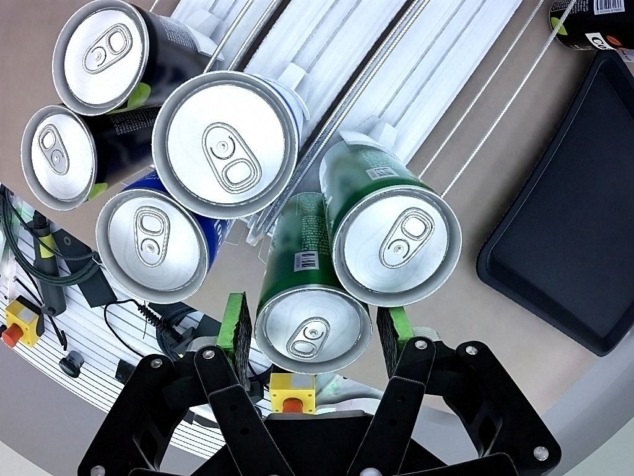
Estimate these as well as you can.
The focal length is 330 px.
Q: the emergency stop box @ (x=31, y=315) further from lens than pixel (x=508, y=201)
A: yep
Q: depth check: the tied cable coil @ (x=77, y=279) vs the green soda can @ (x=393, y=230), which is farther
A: the tied cable coil
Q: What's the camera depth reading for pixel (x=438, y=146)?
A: approx. 24.9 centimeters
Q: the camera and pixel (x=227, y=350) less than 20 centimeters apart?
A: yep
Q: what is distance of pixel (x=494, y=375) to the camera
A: approx. 9.3 centimeters
